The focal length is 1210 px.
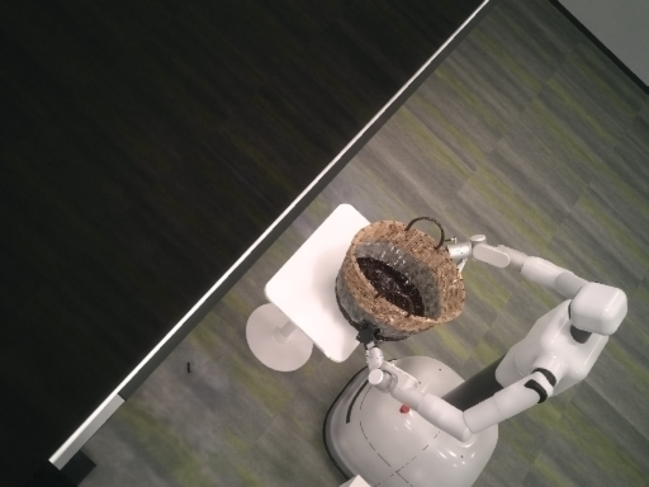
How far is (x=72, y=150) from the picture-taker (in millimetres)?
4913

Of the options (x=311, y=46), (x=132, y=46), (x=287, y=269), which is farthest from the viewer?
(x=311, y=46)

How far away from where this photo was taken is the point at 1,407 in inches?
169.48

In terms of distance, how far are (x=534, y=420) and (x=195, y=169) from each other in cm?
185.4

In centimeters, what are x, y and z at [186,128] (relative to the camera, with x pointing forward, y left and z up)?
(522.1, 59.3, 49.4)

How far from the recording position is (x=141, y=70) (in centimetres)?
525.0

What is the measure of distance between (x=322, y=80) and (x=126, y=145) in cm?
111.1

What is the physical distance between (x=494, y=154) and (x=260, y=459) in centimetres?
214.5

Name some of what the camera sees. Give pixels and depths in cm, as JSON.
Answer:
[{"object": "clothes basket", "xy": [392, 308], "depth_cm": 415.3}]

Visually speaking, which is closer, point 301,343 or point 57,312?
point 57,312

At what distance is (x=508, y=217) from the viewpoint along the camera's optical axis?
19.211 ft

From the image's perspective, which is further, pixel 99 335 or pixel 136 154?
pixel 136 154

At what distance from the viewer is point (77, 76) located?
508.5cm

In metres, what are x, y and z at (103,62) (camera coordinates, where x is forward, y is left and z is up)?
(5.176, 0.945, 0.772)

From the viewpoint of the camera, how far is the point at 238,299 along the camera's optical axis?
16.251 feet

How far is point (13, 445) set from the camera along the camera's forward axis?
4.262 metres

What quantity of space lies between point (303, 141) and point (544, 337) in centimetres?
191.2

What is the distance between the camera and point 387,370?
4091 mm
